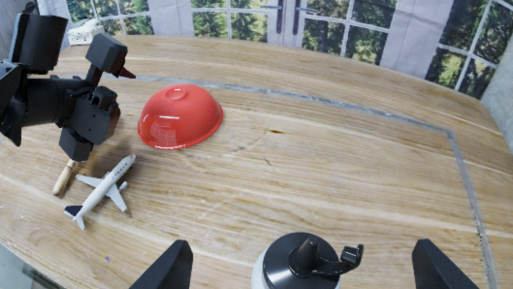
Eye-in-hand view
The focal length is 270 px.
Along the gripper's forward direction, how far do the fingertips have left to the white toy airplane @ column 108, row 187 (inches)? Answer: About 7.6 inches
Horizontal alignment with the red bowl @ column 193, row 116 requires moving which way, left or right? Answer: Left
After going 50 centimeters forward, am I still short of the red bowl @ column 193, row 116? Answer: No
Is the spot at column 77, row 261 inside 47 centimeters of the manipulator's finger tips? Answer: Yes
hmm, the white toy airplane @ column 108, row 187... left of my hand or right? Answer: Left
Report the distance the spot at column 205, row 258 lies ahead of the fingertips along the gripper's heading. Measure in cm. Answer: About 12.7 centimeters
